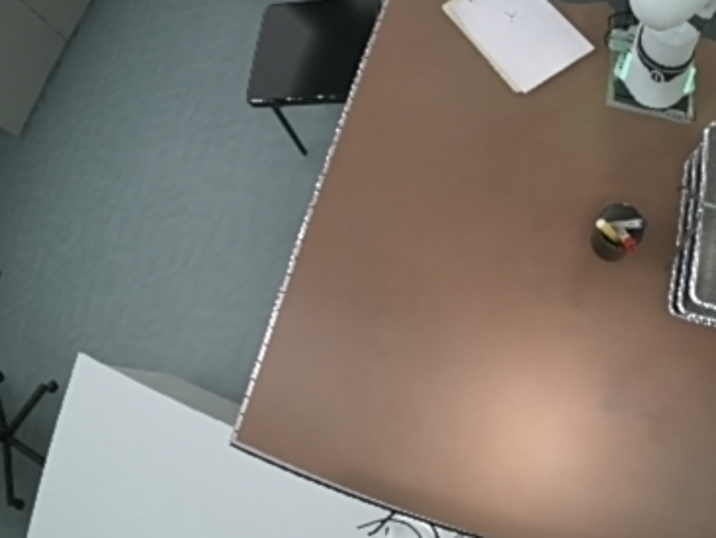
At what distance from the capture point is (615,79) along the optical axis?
107.4 centimetres

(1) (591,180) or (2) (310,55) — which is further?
(2) (310,55)

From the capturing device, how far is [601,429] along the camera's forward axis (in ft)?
3.083

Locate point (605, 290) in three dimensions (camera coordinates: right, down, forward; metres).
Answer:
(0.475, 0.051, 0.995)

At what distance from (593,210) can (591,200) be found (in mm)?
21

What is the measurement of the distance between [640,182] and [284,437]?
883 millimetres

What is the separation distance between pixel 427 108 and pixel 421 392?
60.1 cm

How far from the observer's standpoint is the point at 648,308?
0.966 metres

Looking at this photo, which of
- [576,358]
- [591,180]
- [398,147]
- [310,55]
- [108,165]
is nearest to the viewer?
[576,358]

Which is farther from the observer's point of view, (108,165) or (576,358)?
(108,165)

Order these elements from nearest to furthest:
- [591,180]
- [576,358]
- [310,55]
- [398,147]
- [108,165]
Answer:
[576,358] < [591,180] < [398,147] < [310,55] < [108,165]

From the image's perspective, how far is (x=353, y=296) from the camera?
3.648ft

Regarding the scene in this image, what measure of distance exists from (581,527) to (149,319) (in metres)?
1.703

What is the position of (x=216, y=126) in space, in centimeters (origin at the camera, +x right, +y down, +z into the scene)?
(-59.3, -58.8, 219.6)

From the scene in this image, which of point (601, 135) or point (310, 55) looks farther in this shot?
point (310, 55)

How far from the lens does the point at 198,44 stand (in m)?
2.339

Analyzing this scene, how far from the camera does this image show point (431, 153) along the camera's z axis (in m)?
1.143

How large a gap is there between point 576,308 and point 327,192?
0.567 metres

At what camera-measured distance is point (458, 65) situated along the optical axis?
3.857 feet

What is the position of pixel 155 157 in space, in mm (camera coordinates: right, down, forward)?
(-873, -466, 2235)

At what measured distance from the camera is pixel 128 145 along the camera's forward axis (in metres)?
2.291

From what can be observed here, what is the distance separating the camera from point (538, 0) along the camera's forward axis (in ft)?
3.806

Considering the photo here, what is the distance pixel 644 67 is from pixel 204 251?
1648mm
